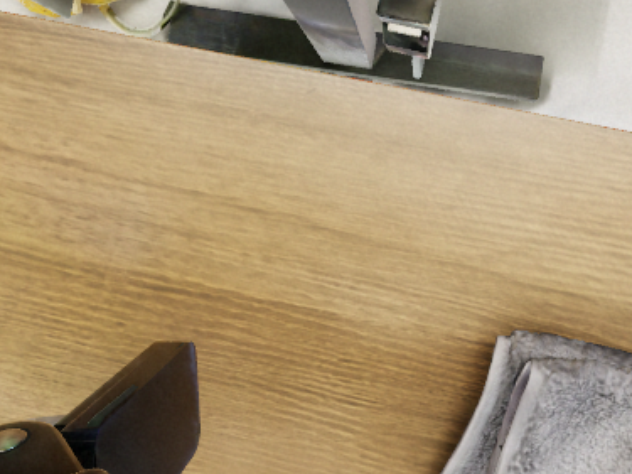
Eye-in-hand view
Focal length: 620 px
Can you tell how far the point at column 304, row 64 is from the camera in cm?
95.2
distance camera the point at column 474, row 296
I need it in cm.
27.8
Estimate the camera's range to the point at column 300, row 127. I need it in cm.
28.7
depth of the point at column 536, row 31
I need it in cm.
93.1
What's the z-distance of the point at column 32, row 444 from the camera in cm?
8.3
The point at column 250, row 225 or the point at column 108, row 390, farther from camera?
point at column 250, row 225
What's the distance between the point at column 300, row 127 and the point at column 32, row 444 in cm?
22.0
